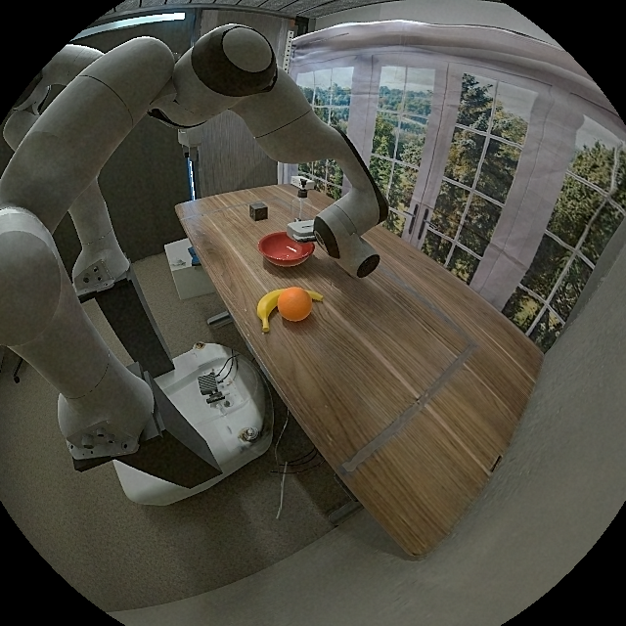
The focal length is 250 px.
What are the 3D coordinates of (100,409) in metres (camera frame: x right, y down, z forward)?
(-0.307, 0.139, 0.252)

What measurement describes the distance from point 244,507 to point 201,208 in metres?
1.376

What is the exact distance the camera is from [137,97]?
0.475 ft

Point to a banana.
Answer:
(267, 303)

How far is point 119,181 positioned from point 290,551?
2.750 meters

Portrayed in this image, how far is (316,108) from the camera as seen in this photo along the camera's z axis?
963 millimetres

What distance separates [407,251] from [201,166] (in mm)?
2081

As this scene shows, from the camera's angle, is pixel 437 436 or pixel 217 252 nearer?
pixel 437 436

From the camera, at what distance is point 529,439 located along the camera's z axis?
1.031ft

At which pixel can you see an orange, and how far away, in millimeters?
[298,300], 523 millimeters

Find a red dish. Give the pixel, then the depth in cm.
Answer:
(278,242), 76.0 cm

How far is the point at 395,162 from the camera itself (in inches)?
32.28

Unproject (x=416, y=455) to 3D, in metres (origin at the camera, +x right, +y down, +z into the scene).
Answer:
(0.183, 0.253, 0.371)

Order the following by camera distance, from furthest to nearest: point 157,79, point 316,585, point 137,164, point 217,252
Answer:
point 137,164
point 217,252
point 316,585
point 157,79

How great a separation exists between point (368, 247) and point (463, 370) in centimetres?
36.5

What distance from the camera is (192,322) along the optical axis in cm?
162.2

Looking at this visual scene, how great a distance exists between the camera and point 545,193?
1.438ft

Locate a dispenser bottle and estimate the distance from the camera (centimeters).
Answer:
[298, 205], 73.5 centimeters

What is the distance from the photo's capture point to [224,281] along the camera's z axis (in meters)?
0.647

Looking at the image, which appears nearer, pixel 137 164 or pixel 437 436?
pixel 437 436

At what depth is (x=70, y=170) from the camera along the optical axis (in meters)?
0.131
